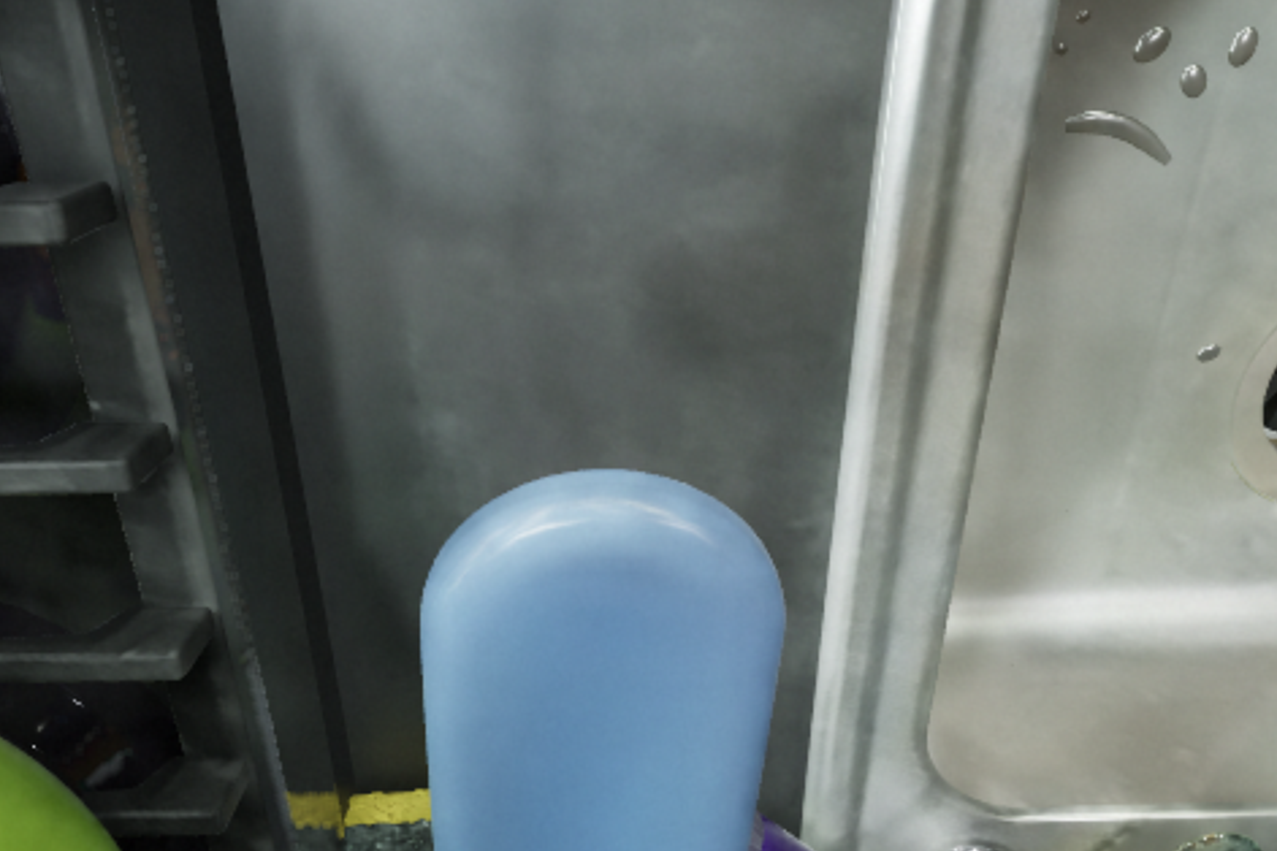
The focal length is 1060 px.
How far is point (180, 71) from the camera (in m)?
0.267
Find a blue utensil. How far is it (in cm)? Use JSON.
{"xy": [605, 733], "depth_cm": 5.2}
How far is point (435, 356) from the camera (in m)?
0.349
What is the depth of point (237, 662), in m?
0.311
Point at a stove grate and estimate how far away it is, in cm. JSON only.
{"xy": [25, 25], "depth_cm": 22.7}
